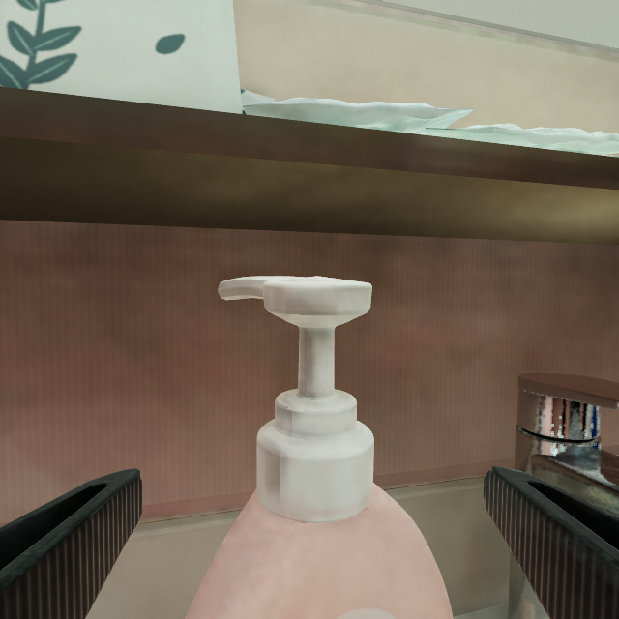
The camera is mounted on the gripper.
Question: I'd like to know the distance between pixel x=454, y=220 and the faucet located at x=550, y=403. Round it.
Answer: 11 centimetres.

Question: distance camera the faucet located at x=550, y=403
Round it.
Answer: 22 centimetres.

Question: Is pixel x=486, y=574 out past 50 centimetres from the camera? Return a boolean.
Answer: False

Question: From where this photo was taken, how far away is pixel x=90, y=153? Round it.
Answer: 14 centimetres.

